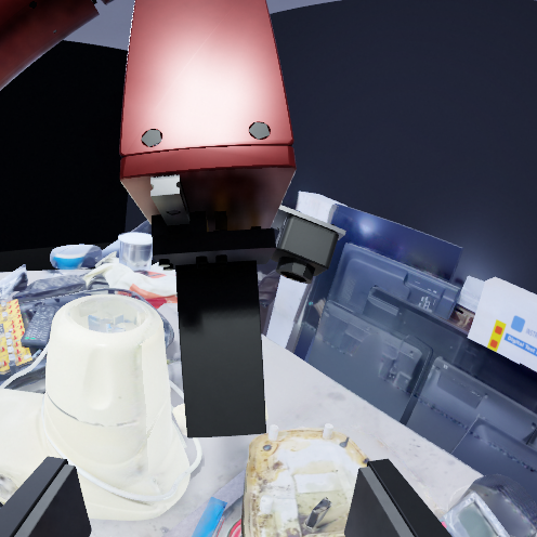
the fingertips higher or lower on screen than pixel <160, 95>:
Lower
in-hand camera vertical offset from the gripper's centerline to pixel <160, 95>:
Up by 11.2 centimetres
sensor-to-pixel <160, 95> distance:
8.0 centimetres
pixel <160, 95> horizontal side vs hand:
Left
